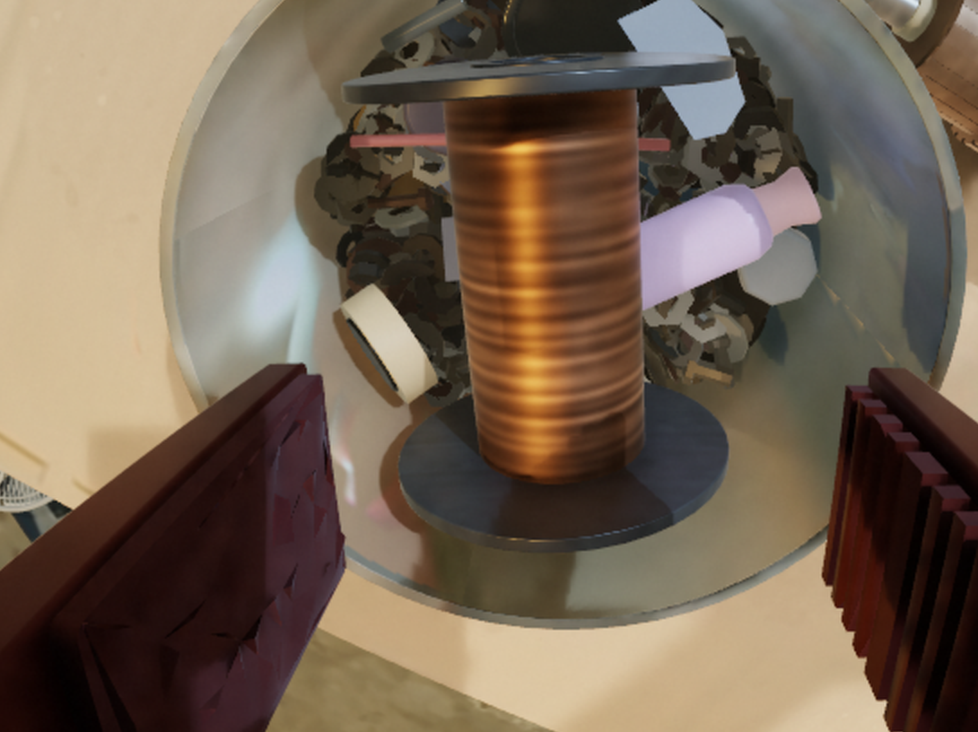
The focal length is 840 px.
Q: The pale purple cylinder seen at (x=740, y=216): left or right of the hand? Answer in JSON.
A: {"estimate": "right"}
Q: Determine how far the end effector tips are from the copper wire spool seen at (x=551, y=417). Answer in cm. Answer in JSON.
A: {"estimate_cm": 4.4}
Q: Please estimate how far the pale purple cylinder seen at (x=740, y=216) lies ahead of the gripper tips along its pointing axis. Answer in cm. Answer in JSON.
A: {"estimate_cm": 6.7}
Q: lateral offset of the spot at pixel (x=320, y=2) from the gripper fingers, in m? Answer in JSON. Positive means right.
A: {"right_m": -0.036}
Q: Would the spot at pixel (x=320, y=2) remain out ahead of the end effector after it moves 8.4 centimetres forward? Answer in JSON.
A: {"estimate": false}
